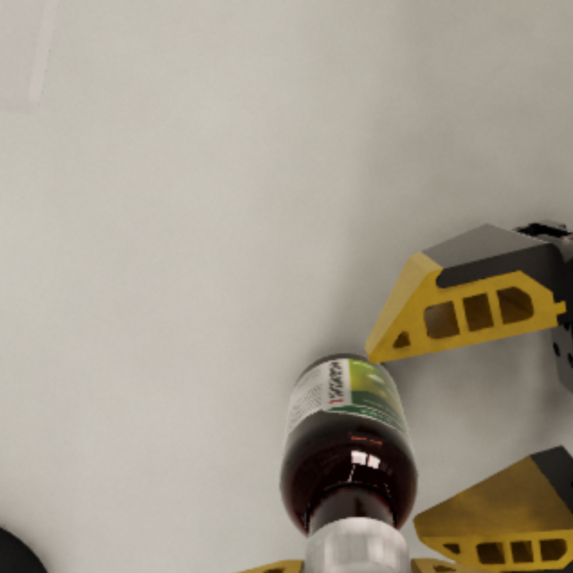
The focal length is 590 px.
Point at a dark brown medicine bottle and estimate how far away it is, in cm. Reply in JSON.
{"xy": [328, 474], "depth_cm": 17.6}
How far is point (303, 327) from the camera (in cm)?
26.0
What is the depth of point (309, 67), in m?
0.230
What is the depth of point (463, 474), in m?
0.280
